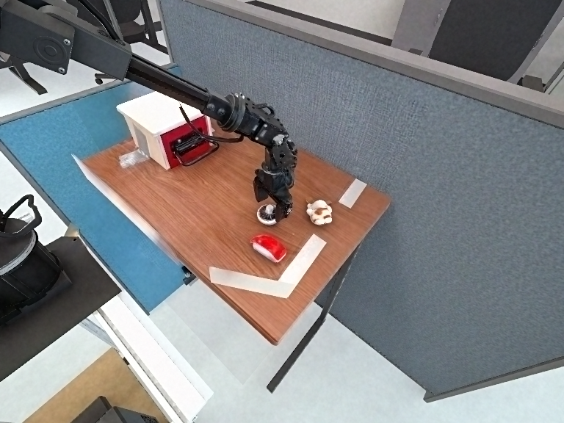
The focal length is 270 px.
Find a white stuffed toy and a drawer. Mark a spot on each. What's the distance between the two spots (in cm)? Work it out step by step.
White stuffed toy: at (317, 215), depth ≈ 52.2 cm
Drawer: at (177, 147), depth ≈ 60.0 cm
Offset in the image plane ≈ 33.3 cm
Depth offset = 60.0 − 52.2 = 7.8 cm
Straight-line distance = √(offset in the image plane² + depth offset²) = √(33.3² + 7.8²) = 34.2 cm
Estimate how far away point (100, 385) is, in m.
0.873
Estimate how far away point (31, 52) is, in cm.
19.8
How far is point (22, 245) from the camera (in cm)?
33.9
